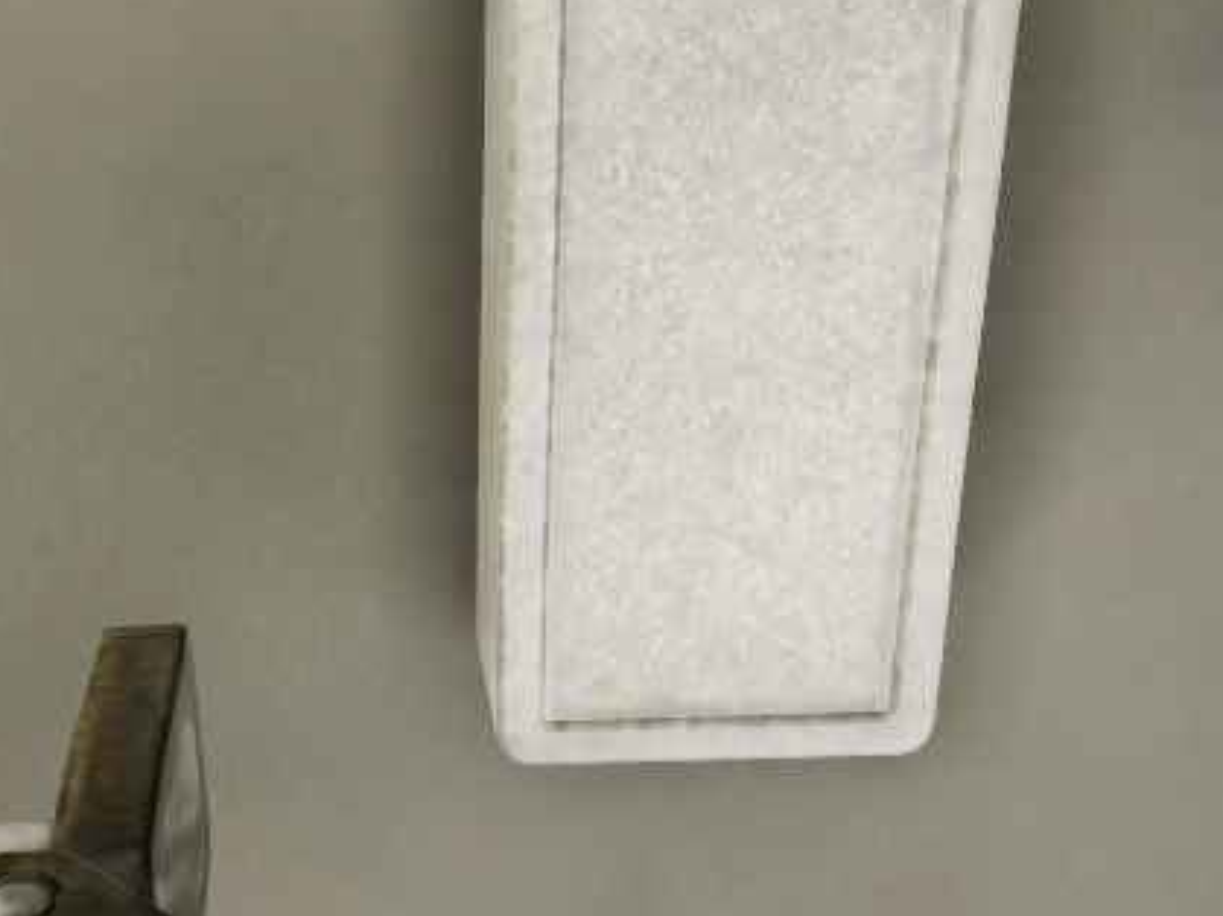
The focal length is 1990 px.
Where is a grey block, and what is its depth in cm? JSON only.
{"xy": [672, 135], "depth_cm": 19.9}
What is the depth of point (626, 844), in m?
0.267
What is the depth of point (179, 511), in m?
0.245
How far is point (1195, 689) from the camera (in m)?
0.259
